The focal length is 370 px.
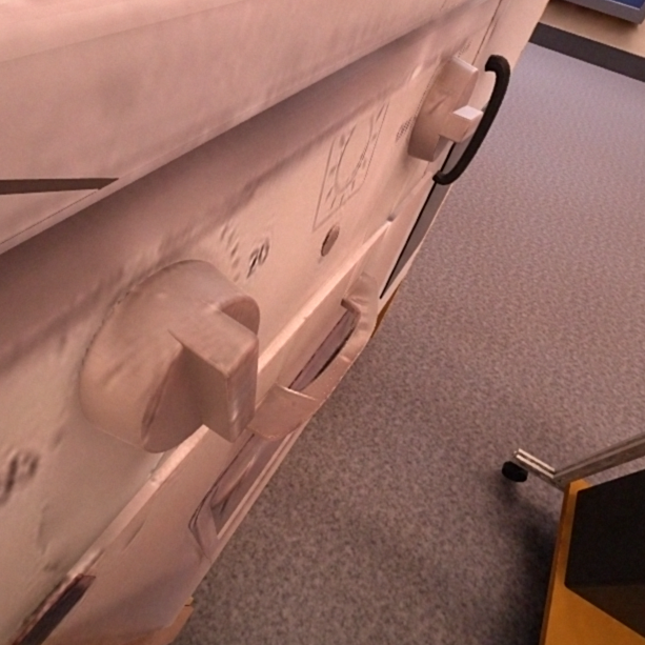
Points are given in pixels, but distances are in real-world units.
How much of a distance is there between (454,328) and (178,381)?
926 millimetres

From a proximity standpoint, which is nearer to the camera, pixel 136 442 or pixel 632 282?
pixel 136 442

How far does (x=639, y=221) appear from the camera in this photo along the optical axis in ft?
4.720

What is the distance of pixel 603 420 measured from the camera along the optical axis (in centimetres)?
84.0

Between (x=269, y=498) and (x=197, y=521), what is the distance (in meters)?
0.459

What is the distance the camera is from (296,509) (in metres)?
0.590

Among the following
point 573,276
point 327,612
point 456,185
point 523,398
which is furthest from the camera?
point 456,185

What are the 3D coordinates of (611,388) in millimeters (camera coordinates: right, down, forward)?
(666, 161, 904)

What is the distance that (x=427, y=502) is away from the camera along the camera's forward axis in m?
0.644

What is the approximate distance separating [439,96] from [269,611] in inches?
24.41

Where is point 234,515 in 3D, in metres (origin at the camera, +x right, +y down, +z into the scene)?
(-0.080, 0.174, 0.313)

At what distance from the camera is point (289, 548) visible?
1.809 ft

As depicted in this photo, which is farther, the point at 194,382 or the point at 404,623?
the point at 404,623

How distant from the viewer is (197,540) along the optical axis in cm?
20.3

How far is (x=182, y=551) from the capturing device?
0.189 metres

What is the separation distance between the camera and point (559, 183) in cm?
151.1

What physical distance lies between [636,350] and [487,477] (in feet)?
2.001
